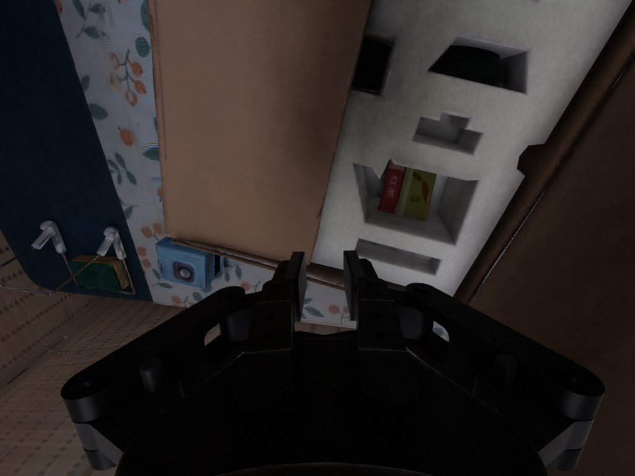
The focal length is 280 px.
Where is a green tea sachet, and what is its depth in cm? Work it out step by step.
Location: (407, 201)
Opposite edges: (400, 190), (431, 197)
Size in pixels = √((431 − 400)² + (197 − 190)²) = 32 px
True size ≈ 3.4 cm
Depth = focal length × true size ÷ size in pixels = 280 × 3.4 ÷ 32 = 29.8 cm
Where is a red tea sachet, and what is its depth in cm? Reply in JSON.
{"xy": [385, 199], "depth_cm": 30.3}
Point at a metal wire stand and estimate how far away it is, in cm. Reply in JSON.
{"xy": [52, 226], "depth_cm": 55.3}
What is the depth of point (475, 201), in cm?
24.1
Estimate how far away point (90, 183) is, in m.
0.50
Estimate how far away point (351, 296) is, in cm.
12.4
